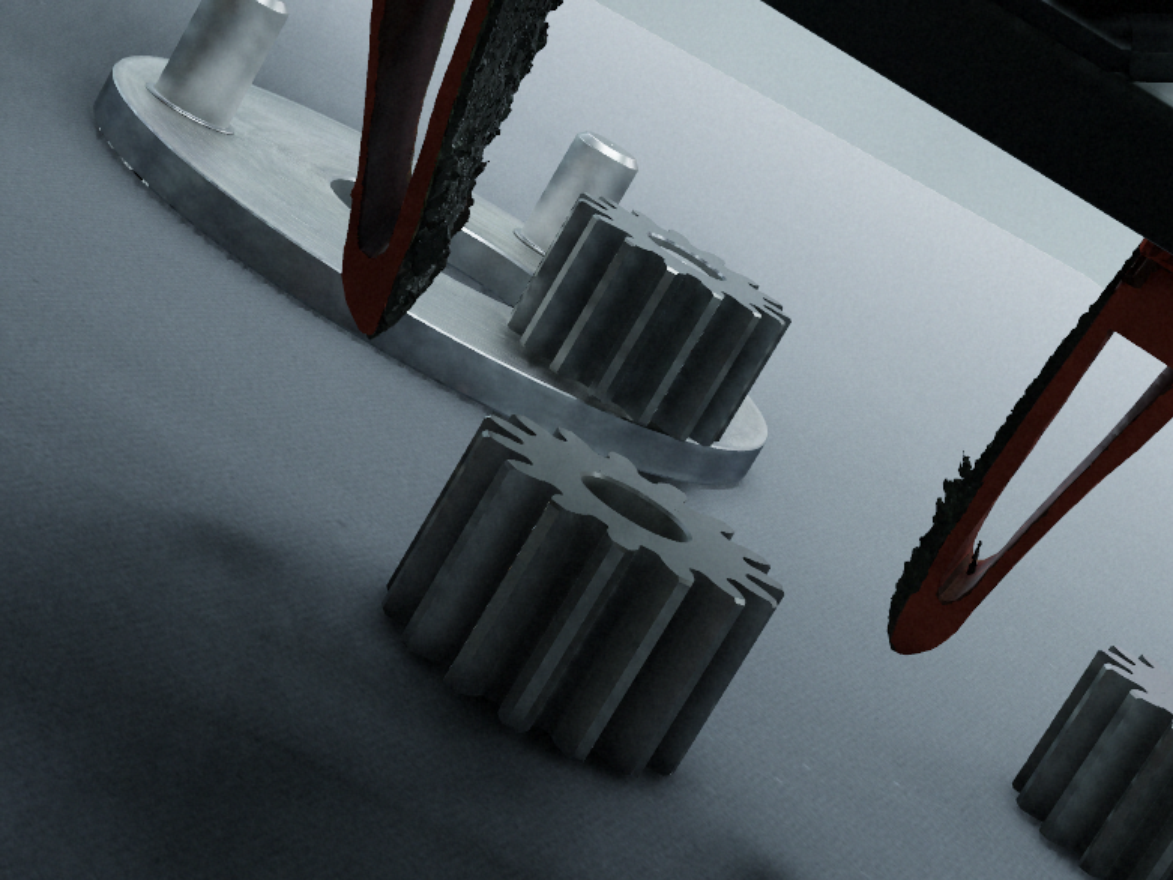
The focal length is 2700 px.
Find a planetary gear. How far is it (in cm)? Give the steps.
Location: (538, 515)
Opposite edges: (429, 510), (726, 687)
Span in pixels = sqrt((726 - 429)^2 + (687 - 510)^2) = 346 px
Real span ≈ 4.1 cm
Depth = focal length * real span / span in pixels = 2700 * 4.1 / 346 = 32.0 cm
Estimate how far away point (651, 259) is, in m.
0.447
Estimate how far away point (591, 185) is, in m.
0.543
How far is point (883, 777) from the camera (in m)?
0.377
